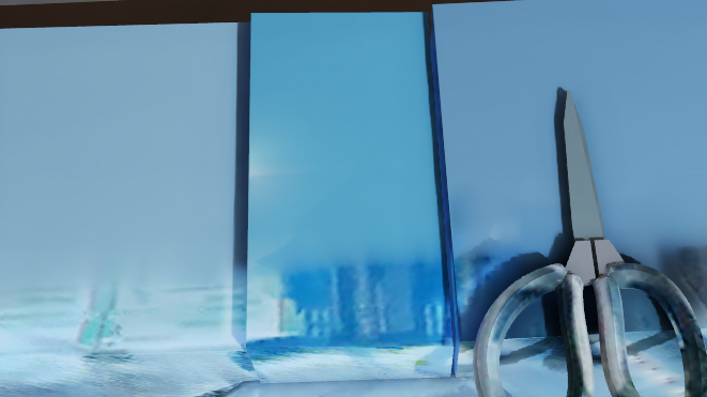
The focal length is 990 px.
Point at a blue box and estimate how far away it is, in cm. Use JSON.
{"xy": [323, 101], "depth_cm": 52.3}
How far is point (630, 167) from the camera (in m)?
0.498
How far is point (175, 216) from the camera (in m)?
0.506
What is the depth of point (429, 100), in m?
0.523
